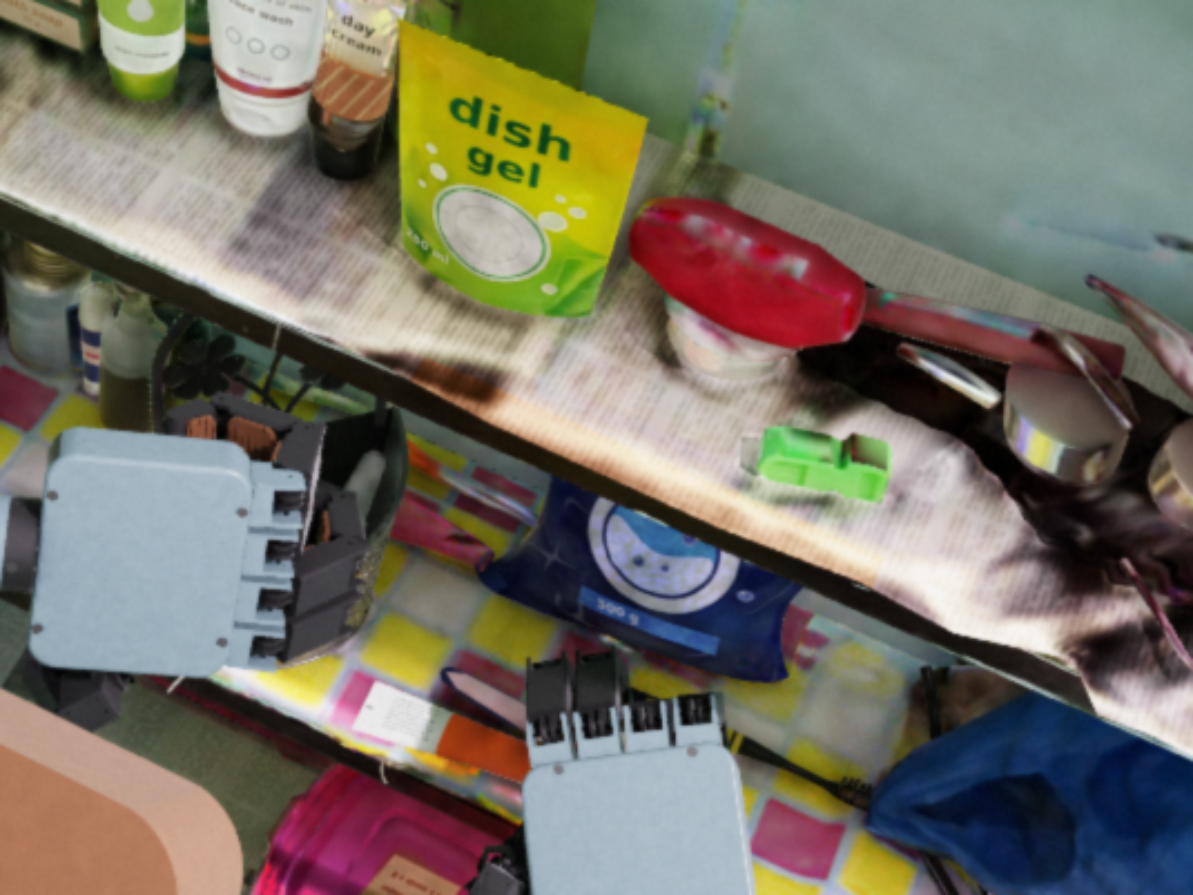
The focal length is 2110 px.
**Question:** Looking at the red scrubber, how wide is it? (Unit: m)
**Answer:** 0.051

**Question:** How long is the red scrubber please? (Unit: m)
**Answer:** 0.109

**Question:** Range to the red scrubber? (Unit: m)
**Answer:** 0.921

